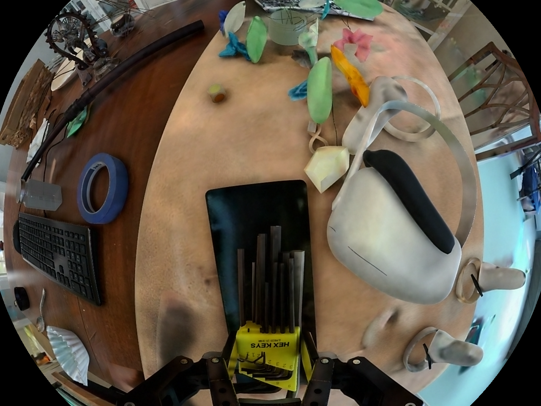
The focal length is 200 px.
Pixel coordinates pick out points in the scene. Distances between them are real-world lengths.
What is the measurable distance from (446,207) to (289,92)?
0.958ft

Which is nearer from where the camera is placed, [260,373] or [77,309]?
[260,373]

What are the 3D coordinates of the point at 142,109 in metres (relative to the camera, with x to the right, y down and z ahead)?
(-0.214, -0.156, 0.254)

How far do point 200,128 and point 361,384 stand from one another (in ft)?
1.012

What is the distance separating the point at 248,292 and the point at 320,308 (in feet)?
0.295

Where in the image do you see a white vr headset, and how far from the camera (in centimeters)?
[383, 219], 13.3 centimeters

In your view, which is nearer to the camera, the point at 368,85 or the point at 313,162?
the point at 313,162

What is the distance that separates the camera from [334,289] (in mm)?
214

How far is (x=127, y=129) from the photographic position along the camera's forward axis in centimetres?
25.0

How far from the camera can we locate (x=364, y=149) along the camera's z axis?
0.548 feet

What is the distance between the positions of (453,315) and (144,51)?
75.2cm

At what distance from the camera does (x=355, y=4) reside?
0.149m

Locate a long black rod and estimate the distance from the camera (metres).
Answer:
(101,84), 0.226 metres

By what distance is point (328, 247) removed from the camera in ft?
0.723

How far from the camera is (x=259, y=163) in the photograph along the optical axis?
232 millimetres

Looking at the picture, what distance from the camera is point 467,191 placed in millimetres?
141

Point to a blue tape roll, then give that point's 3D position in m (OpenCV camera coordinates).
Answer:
(91, 169), at (-0.290, -0.055, 0.222)

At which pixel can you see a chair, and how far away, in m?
(486, 154), 0.369 m

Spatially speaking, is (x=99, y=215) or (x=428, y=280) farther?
(x=99, y=215)

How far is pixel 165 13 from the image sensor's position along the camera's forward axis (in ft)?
0.964

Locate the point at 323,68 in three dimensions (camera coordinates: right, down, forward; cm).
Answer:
(5.0, -12.9, 15.2)

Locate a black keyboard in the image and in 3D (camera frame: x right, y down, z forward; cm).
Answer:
(69,242), at (-34.9, 6.8, 20.7)
